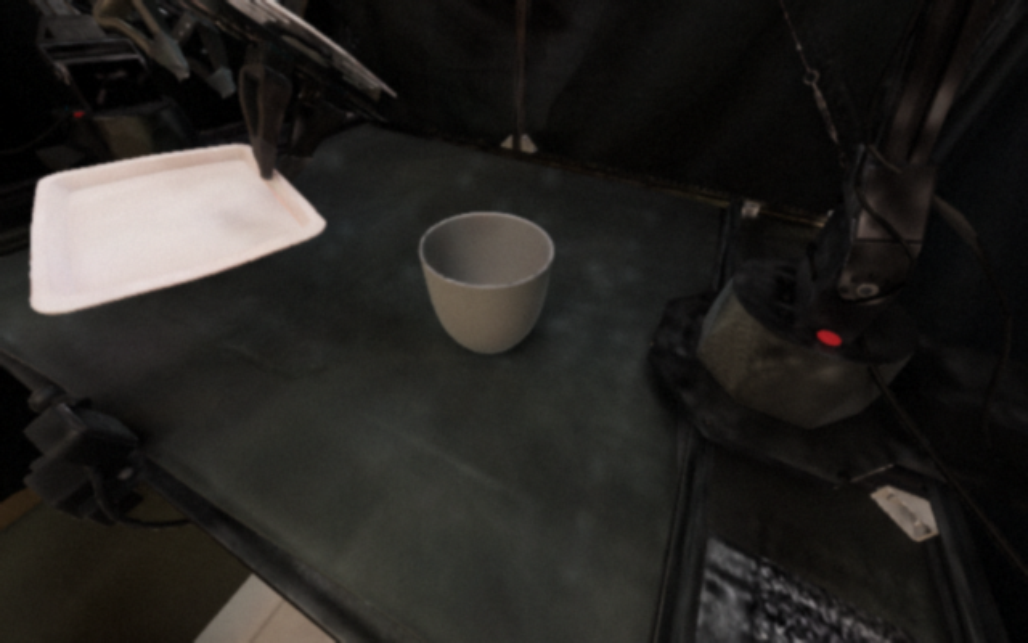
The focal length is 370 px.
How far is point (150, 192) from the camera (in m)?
0.301
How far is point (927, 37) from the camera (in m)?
0.177
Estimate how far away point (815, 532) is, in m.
0.279
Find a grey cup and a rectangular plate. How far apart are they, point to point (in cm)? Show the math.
Grey cup: at (508, 254), depth ≈ 41.0 cm
Rectangular plate: at (101, 251), depth ≈ 23.9 cm
Gap across the image ≈ 26.0 cm
Depth gap = 41.0 − 23.9 = 17.1 cm
Straight-line distance = √(gap across the image² + depth gap²) = √(26.0² + 17.1²) = 31.1 cm
